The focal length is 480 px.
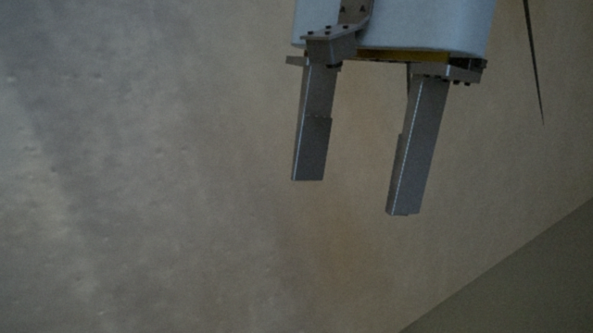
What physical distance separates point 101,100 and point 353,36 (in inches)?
14.01

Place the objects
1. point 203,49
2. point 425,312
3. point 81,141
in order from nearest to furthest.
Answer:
point 81,141, point 203,49, point 425,312

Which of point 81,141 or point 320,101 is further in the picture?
point 81,141

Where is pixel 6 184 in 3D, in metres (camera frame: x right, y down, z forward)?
(-0.315, 0.020, 0.527)

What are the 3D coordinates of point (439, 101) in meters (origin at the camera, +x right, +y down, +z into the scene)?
(0.091, -0.041, 0.307)

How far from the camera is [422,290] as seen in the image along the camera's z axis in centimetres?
104.9

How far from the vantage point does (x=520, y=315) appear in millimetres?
1056

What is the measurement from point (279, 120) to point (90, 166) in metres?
0.260

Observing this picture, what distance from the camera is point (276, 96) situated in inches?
26.73

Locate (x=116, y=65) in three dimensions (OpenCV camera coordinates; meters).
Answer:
(-0.204, -0.115, 0.548)

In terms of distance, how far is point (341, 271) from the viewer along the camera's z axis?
0.881 metres

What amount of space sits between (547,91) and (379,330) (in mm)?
632

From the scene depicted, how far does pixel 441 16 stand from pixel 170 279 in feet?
1.785

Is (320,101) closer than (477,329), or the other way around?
(320,101)

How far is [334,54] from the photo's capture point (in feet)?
0.981

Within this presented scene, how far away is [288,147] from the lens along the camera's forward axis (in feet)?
2.363

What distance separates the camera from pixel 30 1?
48.3cm

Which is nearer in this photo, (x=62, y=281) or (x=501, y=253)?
(x=62, y=281)

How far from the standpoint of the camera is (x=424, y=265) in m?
1.021

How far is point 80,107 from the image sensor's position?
0.542 metres

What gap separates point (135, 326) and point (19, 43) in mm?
399

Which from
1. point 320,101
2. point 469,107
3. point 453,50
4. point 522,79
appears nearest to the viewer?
point 453,50

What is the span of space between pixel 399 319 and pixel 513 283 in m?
0.311
